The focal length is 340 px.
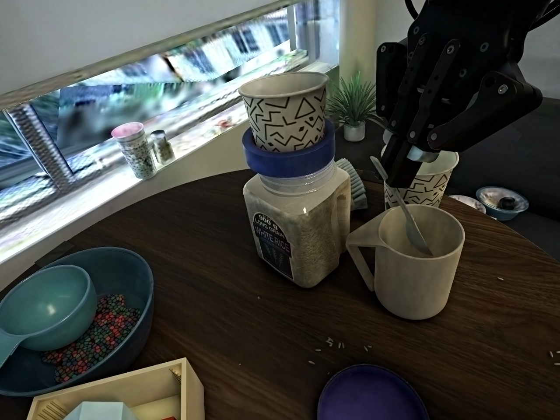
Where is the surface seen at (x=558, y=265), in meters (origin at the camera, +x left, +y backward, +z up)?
(-0.330, -0.403, -0.066)

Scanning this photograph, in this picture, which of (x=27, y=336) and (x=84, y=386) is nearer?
(x=84, y=386)

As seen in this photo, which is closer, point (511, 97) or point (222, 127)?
point (511, 97)

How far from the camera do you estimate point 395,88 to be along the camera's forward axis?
27.9 centimetres

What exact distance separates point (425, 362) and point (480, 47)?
282 millimetres

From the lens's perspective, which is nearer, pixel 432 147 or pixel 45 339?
pixel 432 147

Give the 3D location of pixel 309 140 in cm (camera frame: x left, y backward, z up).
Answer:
(-2.9, -32.8, 6.7)

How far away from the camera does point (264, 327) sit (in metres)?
0.385

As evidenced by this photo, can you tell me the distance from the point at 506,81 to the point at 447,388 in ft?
0.888

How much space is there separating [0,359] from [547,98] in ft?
5.722

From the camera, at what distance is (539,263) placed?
408 mm

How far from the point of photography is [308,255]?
37.5cm

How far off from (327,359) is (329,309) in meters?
0.060

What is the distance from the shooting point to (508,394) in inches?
12.03

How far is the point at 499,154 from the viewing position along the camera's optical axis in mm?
1407

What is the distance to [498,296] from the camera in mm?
381

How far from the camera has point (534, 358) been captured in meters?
0.327
